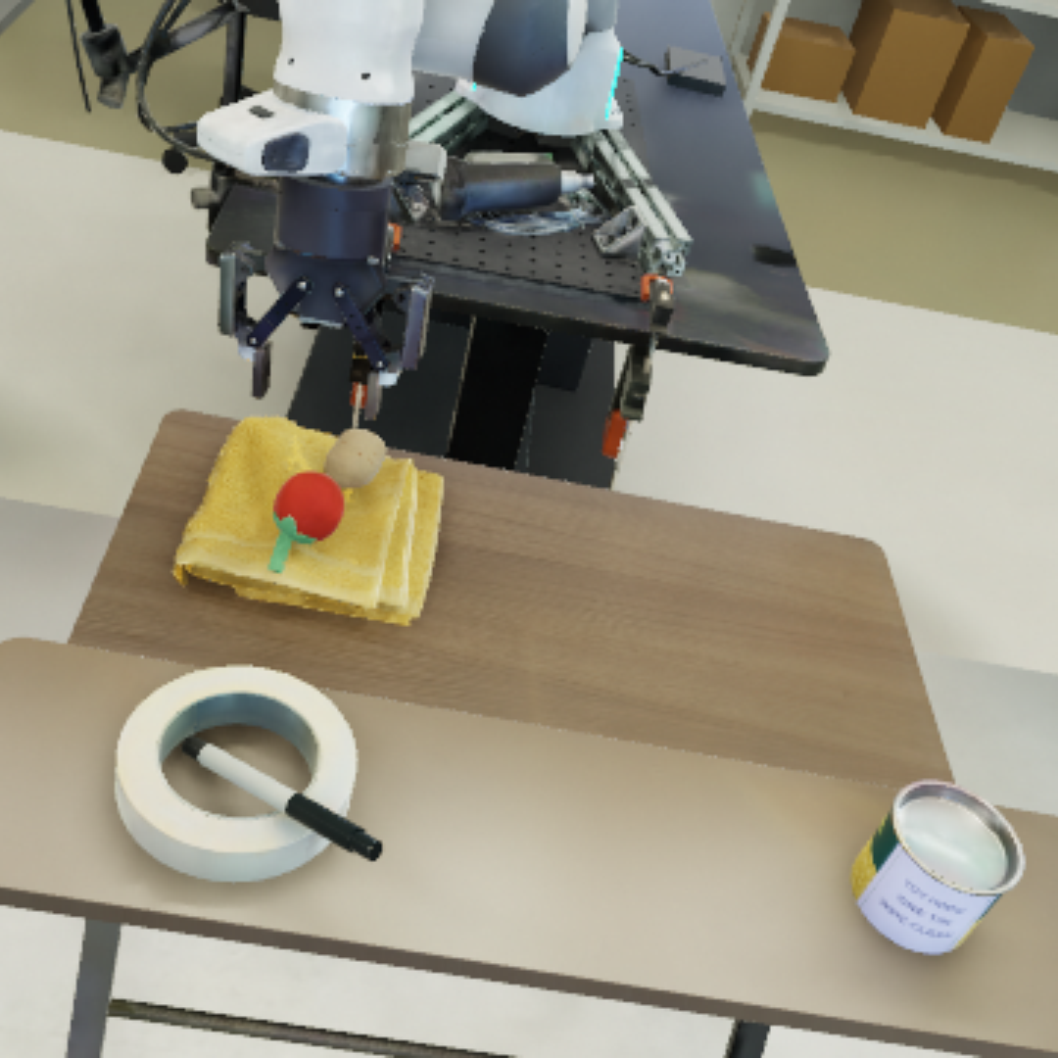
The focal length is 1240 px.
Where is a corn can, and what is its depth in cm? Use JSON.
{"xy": [938, 903], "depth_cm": 59.0}
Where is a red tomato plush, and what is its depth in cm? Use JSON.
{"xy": [318, 504], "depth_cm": 87.9}
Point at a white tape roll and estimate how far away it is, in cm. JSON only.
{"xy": [251, 859], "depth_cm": 56.0}
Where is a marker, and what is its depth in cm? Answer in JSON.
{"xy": [213, 759], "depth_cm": 59.9}
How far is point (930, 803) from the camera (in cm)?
62.6
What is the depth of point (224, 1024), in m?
1.091
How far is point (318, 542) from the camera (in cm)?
91.9
